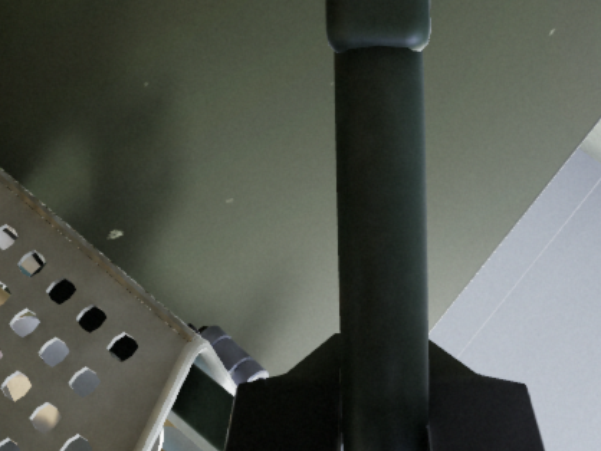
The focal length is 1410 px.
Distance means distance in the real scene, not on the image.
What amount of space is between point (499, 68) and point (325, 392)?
44.2 centimetres

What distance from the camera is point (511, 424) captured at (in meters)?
0.152

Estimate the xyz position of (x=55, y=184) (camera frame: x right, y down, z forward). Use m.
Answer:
(-0.075, -0.012, 0.435)

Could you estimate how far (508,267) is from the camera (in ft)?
6.588

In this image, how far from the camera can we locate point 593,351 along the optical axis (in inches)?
75.71

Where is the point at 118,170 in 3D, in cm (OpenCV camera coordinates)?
(-5.8, -1.8, 45.2)

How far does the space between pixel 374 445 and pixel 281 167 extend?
1.208 feet

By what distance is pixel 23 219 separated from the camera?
300mm

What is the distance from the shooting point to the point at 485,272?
2021mm

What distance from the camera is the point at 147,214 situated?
47.6 cm

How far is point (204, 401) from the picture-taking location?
10.72 inches

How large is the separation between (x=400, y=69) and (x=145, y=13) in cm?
28.1

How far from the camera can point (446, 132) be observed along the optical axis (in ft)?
1.929
